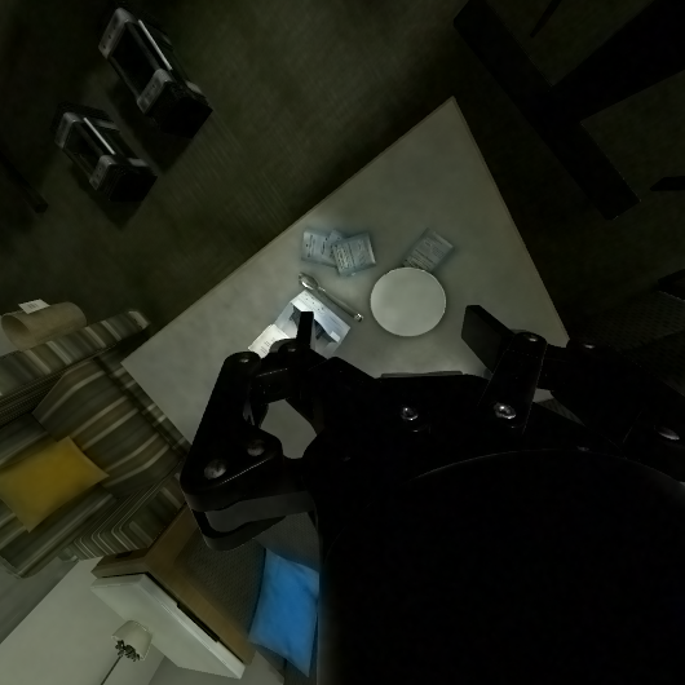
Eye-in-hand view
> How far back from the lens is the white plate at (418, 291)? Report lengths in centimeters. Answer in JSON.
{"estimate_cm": 53.2}
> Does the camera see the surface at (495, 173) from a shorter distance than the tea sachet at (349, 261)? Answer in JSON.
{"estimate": false}
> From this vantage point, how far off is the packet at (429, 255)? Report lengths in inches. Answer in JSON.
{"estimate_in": 19.6}
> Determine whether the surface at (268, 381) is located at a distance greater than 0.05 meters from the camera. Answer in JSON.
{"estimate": true}
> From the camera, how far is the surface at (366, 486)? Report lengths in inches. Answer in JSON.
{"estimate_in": 2.7}
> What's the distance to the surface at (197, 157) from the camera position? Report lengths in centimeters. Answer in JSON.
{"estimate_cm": 96.7}
